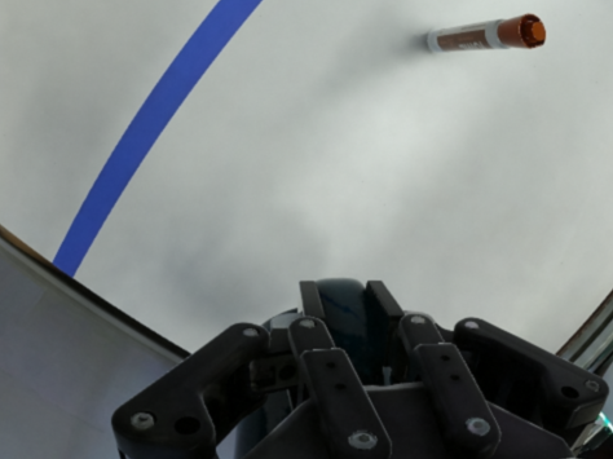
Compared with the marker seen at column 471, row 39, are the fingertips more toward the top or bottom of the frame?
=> bottom
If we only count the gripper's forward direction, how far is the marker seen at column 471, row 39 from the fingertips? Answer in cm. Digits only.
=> 5.9
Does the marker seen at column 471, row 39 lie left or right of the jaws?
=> right
